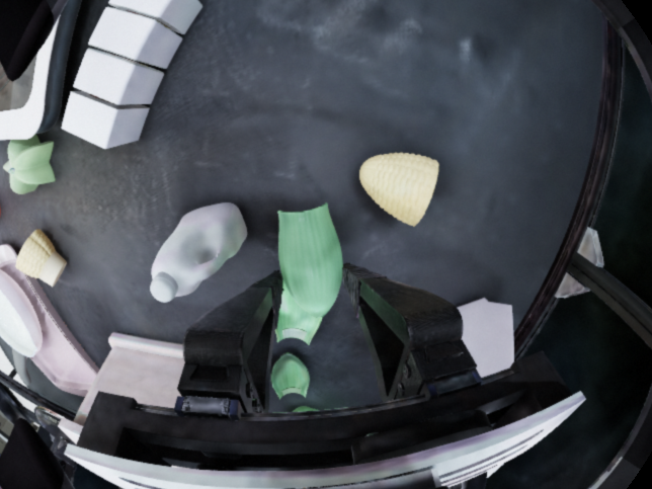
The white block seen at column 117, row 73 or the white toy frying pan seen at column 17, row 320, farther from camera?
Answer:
white toy frying pan
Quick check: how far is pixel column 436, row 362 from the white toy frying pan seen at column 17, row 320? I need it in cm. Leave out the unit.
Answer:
41.8
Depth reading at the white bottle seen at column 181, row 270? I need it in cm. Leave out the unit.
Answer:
10.4
